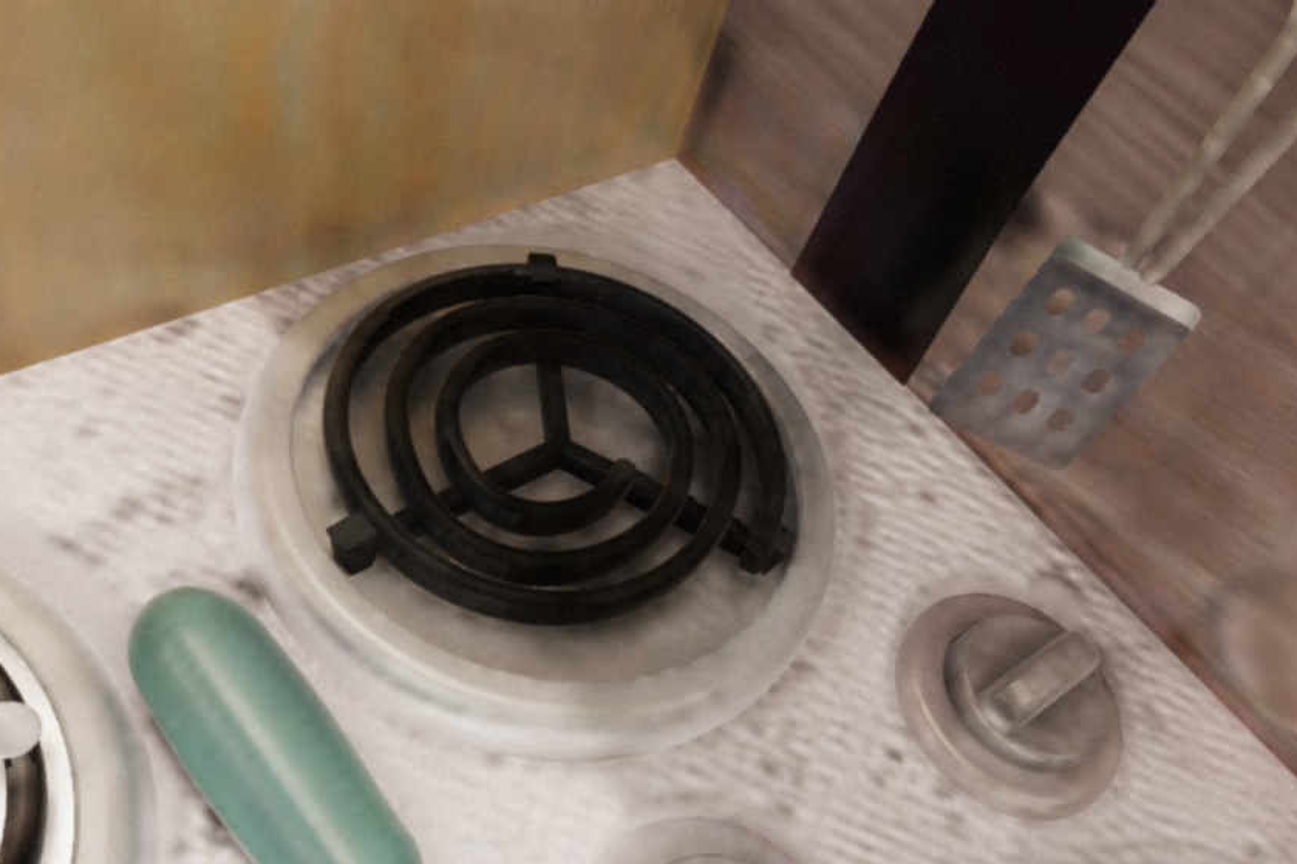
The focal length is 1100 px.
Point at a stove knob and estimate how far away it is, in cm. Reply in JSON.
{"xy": [1019, 716], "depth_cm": 22.6}
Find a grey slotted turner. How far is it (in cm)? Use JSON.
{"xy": [1027, 439], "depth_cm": 21.4}
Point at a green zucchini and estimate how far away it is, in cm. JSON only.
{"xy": [263, 784], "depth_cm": 17.4}
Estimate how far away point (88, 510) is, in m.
0.218
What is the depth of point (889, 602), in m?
0.257
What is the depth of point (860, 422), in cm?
28.9
